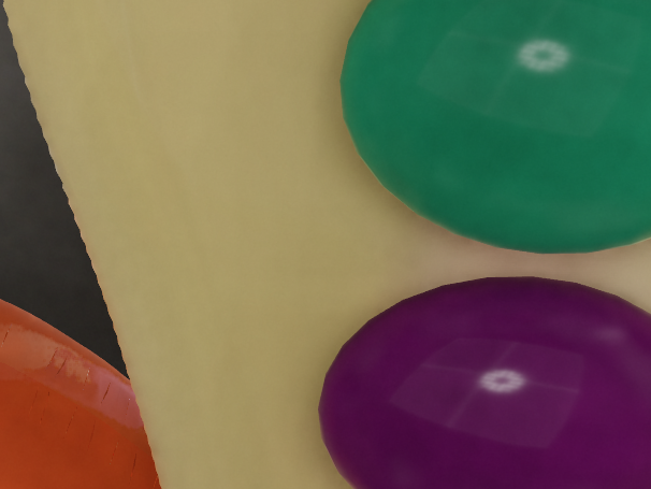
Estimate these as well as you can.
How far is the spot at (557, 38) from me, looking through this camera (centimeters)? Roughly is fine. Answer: 5 cm
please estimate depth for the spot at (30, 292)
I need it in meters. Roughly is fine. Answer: 0.21 m
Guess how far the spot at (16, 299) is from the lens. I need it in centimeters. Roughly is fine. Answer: 21 cm
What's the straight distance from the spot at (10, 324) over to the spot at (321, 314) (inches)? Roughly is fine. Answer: 1 in
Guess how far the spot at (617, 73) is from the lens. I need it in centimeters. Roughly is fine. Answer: 5 cm
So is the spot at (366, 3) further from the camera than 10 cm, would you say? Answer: No
